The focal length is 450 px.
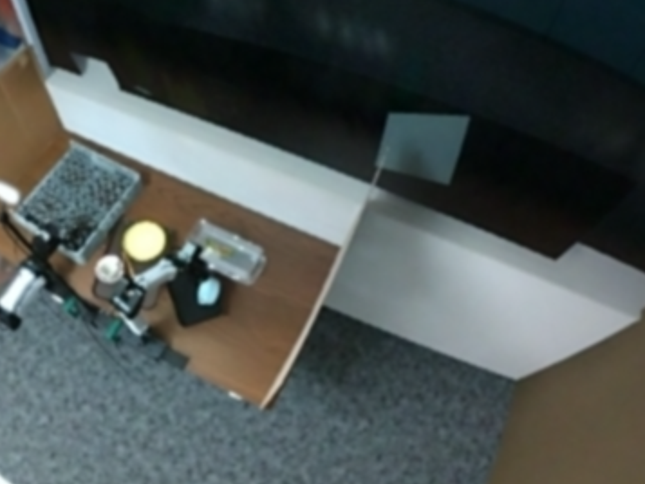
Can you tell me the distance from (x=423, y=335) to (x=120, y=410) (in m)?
1.746

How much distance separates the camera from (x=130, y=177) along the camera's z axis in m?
1.995

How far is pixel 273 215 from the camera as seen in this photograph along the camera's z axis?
205.0cm

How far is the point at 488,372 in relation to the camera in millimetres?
2670

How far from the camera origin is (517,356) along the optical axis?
2388 mm

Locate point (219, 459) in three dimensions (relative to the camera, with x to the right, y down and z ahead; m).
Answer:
(-0.488, 1.190, 2.211)

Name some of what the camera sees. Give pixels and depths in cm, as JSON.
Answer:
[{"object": "yellow plate", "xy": [136, 239], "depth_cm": 189.5}, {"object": "grey dishwasher rack", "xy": [111, 174], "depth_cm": 201.5}, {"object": "clear plastic container", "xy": [237, 262], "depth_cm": 193.0}]

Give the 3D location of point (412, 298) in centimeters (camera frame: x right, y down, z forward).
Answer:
(45.7, 28.9, 224.3)

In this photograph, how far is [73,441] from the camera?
207.7 cm

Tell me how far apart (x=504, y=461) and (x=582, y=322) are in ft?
3.211

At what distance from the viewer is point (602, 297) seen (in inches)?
67.31

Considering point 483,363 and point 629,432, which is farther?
point 483,363

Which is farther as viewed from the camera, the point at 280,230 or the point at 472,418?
the point at 472,418

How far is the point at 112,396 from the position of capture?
88.39 inches

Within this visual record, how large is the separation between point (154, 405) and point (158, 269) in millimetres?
1224

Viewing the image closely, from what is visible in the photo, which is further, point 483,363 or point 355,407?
point 483,363

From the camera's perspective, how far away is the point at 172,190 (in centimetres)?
204.9

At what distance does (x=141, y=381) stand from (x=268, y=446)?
0.786 meters
